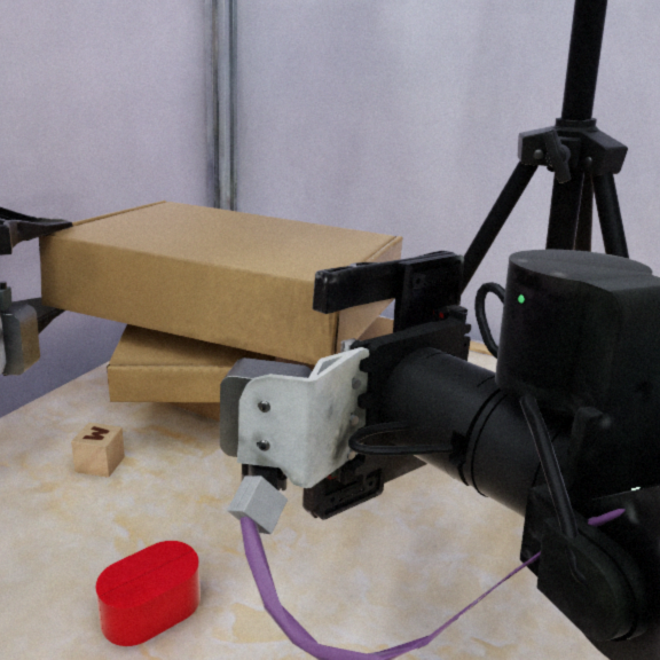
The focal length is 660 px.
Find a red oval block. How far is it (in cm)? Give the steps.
Pixel: (160, 594)
Edges: (130, 555), (167, 628)
Size in pixels = √((167 - 130)² + (628 - 555)²) = 82 px
Real size ≈ 4.9 cm
Depth = focal length × real size / size in pixels = 660 × 4.9 / 82 = 39.4 cm
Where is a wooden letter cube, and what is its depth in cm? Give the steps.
Pixel: (100, 445)
Edges: (71, 445), (124, 453)
Size in pixels = √((124 - 71)² + (453 - 445)²) = 54 px
Real size ≈ 4.5 cm
Depth = focal length × real size / size in pixels = 660 × 4.5 / 54 = 55.0 cm
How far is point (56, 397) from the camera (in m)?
0.643
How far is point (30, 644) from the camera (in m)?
0.391
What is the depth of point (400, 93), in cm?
75.2
